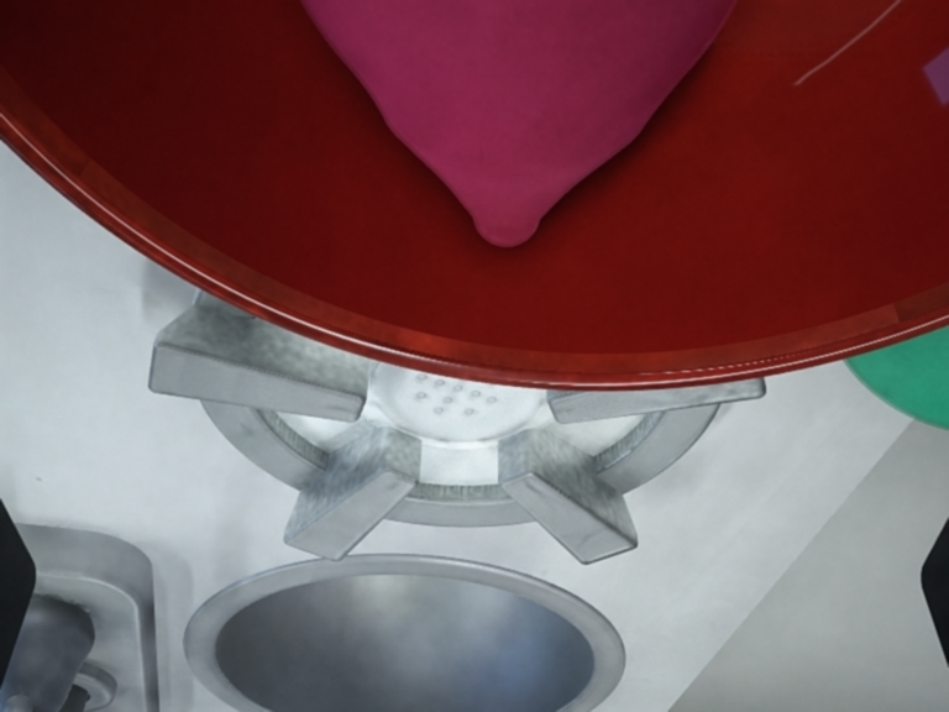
Compared with the jaws, the spot at pixel (657, 530) is off to the right.
The spot at pixel (881, 194) lies ahead of the gripper tips, along the gripper axis, by 61 mm.
The left/right displacement of the spot at pixel (881, 194) relative to the tool tip is 57 mm to the right.
In the pointing direction, the distance still to close between the jaws and the spot at pixel (151, 197) is 48 mm.
